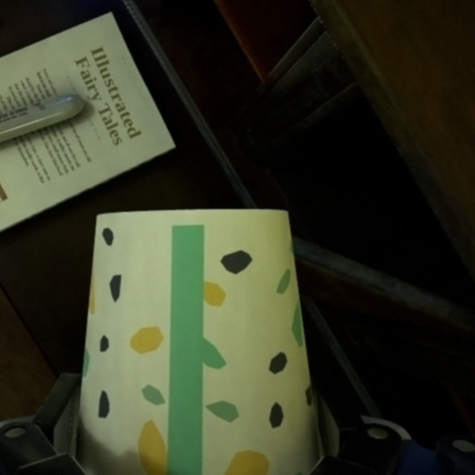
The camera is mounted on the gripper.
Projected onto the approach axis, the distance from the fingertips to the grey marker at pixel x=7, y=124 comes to 10 inches.
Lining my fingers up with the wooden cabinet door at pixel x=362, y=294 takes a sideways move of 4 inches right.
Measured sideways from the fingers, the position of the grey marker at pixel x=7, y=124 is 6 inches left.
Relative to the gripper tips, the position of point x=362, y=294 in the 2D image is higher.
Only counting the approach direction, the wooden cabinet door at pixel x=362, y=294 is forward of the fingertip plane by 5 inches.
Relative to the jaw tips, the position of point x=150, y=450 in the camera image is lower.
